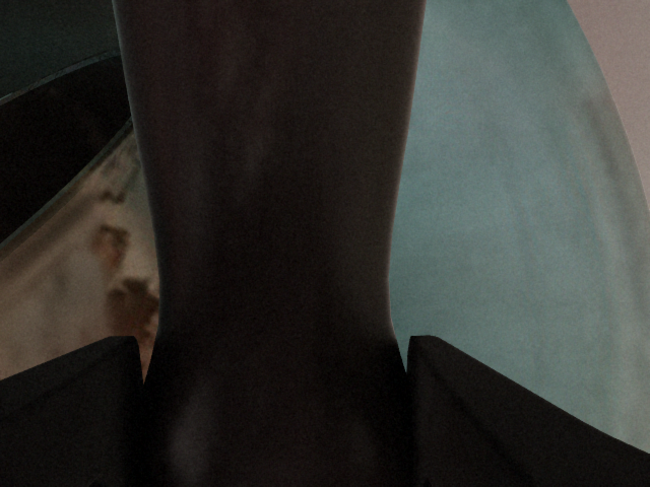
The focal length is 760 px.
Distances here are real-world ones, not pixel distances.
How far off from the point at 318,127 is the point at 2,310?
15.1 centimetres

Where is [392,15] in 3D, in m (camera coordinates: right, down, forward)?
(0.006, -0.019, 0.064)

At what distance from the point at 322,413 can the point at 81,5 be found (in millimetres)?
307

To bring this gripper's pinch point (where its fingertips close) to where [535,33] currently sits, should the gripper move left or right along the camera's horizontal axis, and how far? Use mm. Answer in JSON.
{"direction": "right", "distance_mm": 71}

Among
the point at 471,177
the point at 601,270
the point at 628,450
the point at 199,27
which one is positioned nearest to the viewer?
the point at 628,450

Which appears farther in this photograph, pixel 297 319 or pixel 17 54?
pixel 17 54

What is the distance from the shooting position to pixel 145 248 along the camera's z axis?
220mm

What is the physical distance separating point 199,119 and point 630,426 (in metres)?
0.205

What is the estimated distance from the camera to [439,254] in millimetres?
305

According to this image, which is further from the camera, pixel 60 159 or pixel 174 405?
pixel 60 159

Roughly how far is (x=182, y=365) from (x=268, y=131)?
2.3 cm

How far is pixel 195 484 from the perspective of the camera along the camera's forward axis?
0.070 meters

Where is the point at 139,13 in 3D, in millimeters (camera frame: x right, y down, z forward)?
(-16, -19, 64)

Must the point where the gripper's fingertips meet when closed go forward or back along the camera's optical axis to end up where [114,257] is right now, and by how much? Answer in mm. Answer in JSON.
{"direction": "forward", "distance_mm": 132}

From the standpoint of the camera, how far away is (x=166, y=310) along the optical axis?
0.070 m

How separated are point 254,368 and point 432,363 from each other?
0.053 feet

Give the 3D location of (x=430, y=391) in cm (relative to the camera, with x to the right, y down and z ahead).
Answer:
(0.8, 1.2, 6.0)

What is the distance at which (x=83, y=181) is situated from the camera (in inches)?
7.91

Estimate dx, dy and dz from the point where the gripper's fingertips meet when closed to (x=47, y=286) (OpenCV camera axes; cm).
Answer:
(-6.7, -0.4, 11.7)

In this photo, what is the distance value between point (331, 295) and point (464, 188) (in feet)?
0.746

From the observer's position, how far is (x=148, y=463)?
0.071 metres

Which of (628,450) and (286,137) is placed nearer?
(628,450)

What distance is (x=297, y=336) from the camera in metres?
0.067

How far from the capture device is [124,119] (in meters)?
0.369

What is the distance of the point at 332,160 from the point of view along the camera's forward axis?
0.212 feet

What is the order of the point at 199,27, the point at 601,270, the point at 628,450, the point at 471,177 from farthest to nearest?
the point at 471,177
the point at 601,270
the point at 199,27
the point at 628,450

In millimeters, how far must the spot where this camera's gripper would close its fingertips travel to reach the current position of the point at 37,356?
135
